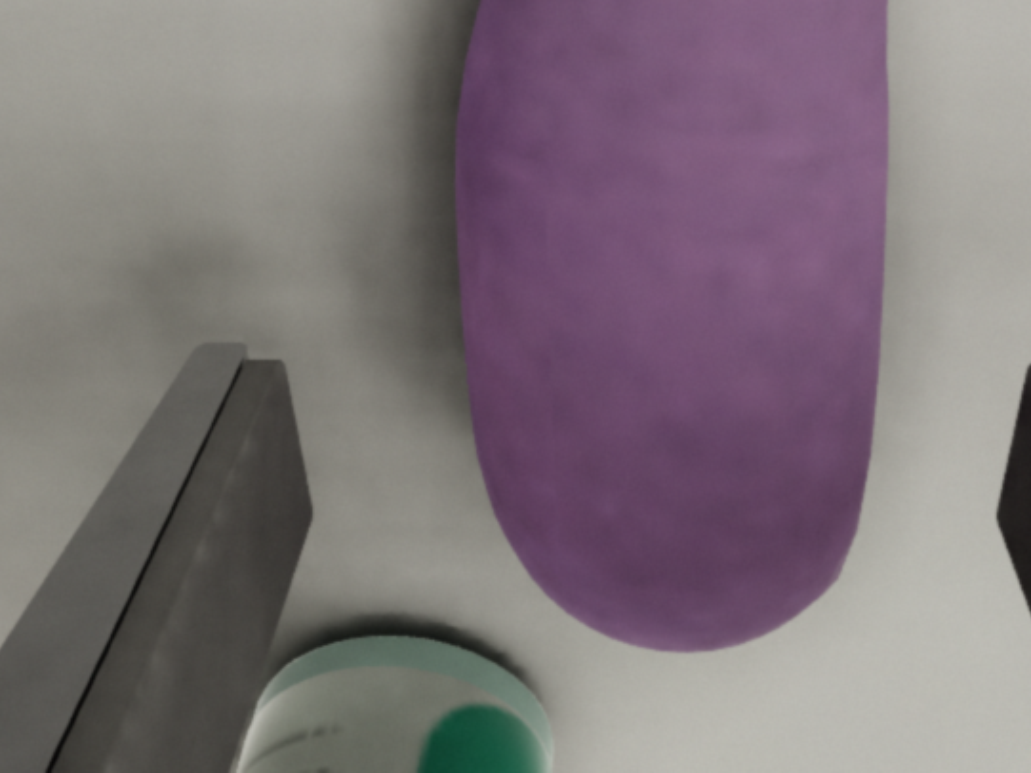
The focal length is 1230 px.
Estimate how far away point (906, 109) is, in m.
0.126
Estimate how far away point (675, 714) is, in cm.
17.9
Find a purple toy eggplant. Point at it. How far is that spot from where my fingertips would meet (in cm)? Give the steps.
Where the fingertips would meet: at (654, 440), depth ≈ 10.7 cm
Purple toy eggplant: at (673, 391), depth ≈ 9.5 cm
Ahead = object depth - fingertip depth = 9.5 - 10.7 = -1.2 cm
Right of the fingertips ≈ 0.1 cm
Down from the fingertips ≈ -0.5 cm
Total distance = √(ahead² + right² + down²) = √((-1.2)² + 0.1² + (-0.5)²) = 1.3 cm
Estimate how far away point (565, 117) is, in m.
0.091
